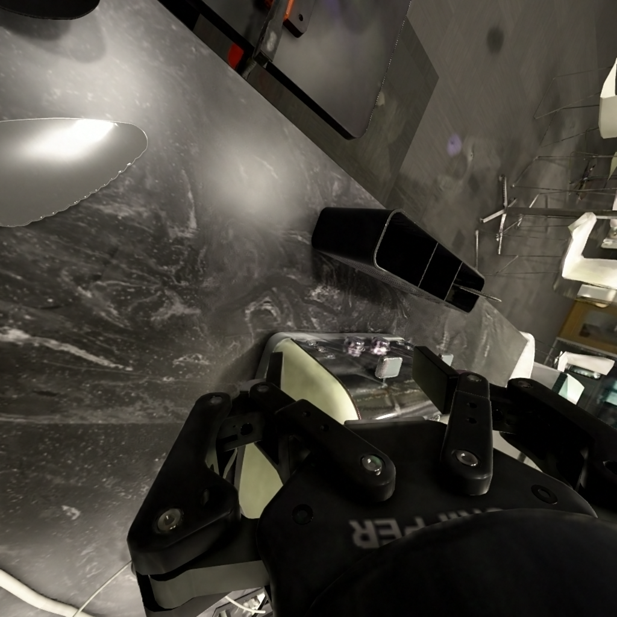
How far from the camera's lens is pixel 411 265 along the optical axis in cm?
32.9

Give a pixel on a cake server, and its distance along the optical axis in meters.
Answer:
[40,149], 0.187 meters

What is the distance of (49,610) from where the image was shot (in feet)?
0.941

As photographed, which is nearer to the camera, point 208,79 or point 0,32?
point 0,32

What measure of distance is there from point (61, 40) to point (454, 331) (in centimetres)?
74.6

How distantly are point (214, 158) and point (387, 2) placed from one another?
1.315 feet

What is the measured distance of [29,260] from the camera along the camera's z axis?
206mm

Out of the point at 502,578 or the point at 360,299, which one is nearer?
the point at 502,578

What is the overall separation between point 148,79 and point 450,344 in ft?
2.338

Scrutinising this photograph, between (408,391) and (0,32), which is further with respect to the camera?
(408,391)

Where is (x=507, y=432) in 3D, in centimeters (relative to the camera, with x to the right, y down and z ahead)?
(8.5, 5.3, 11.5)

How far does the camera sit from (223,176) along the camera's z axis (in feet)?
0.868

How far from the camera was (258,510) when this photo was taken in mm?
319

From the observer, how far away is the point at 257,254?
0.309 metres

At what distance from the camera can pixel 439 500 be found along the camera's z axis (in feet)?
0.221

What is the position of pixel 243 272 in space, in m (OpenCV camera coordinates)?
(-0.074, -0.041, 0.305)

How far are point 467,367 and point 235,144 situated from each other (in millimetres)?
804

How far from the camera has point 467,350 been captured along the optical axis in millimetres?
738

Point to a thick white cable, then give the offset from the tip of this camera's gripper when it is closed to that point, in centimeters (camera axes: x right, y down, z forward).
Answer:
(10, 582), offset (-31.0, 23.4, 8.6)
